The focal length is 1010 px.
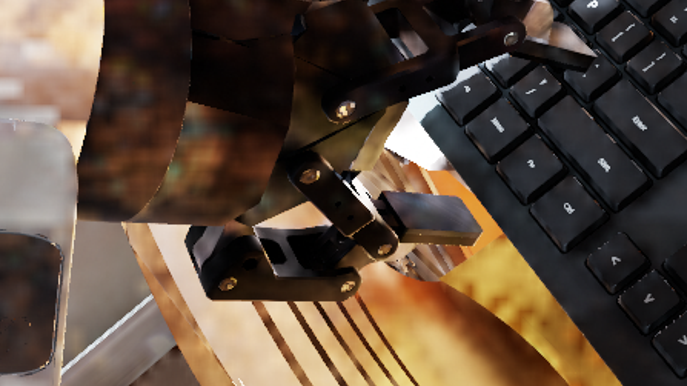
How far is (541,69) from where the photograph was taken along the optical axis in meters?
0.387

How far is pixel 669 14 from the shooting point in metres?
0.373

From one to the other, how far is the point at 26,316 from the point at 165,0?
0.080 metres

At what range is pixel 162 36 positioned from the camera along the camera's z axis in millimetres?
244

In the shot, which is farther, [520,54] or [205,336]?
[205,336]

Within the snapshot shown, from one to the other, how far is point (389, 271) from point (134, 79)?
19.44 inches

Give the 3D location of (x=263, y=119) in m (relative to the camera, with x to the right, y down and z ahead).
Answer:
(-0.020, -0.019, 0.260)

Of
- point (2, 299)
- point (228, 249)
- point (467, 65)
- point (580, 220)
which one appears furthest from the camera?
point (580, 220)

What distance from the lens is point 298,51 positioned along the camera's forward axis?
0.280 metres

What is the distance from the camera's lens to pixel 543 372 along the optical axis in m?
0.706

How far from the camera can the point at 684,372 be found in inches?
12.43

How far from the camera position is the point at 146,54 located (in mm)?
241

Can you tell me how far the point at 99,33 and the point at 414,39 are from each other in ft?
0.365

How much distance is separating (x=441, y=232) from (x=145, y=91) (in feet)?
0.499

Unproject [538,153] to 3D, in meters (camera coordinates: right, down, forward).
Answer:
(0.072, -0.015, 0.372)

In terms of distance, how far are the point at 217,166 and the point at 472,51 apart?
90mm

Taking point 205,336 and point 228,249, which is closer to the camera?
point 228,249

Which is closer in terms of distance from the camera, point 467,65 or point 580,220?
point 467,65

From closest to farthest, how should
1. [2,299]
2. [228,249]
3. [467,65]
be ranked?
[2,299] → [467,65] → [228,249]

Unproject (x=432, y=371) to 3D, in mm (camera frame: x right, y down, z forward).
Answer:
(52, 104, 596)

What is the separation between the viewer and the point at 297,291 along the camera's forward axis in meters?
0.347

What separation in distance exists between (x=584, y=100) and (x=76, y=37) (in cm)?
21.3

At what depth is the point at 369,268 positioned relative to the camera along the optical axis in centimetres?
65.3
